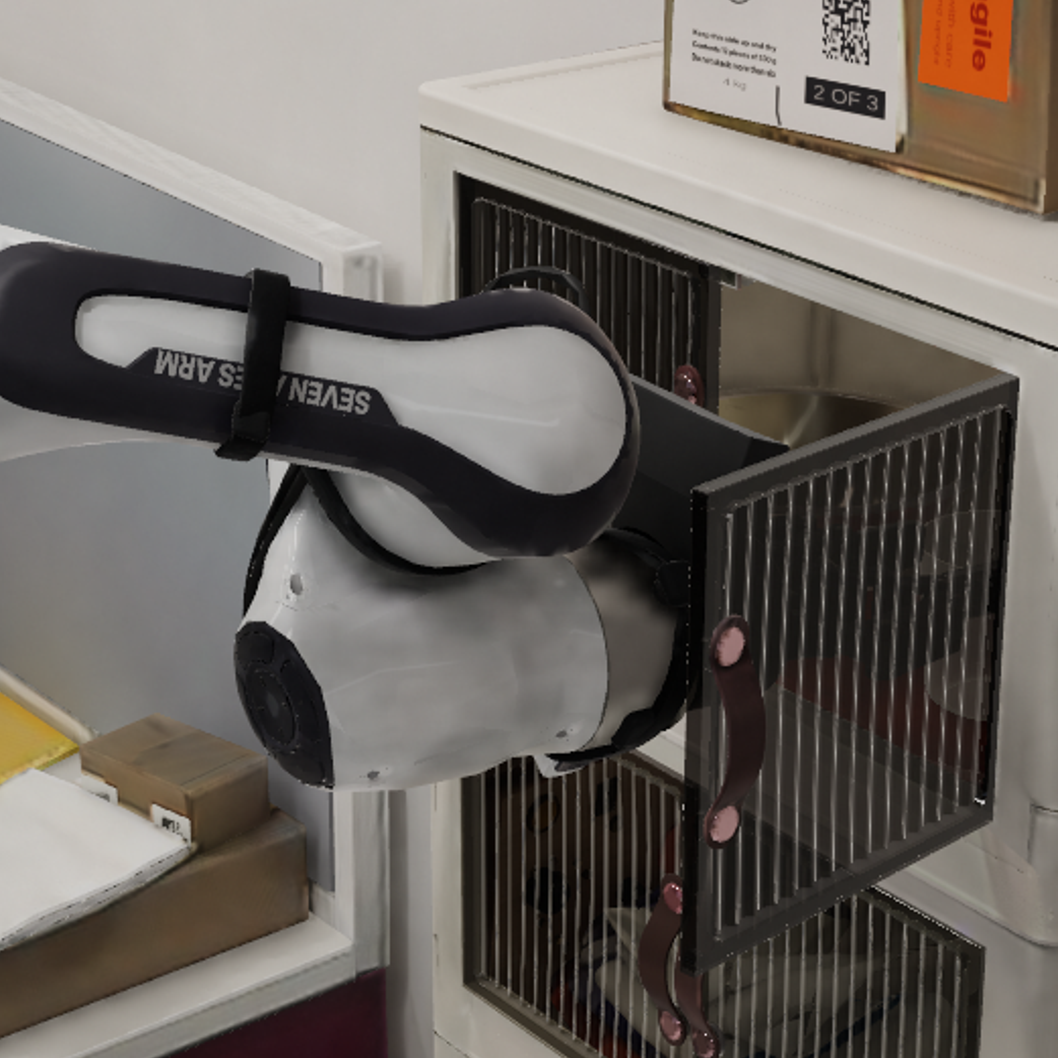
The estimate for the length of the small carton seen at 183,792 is 0.16 metres.
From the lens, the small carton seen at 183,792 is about 2.25 metres away.
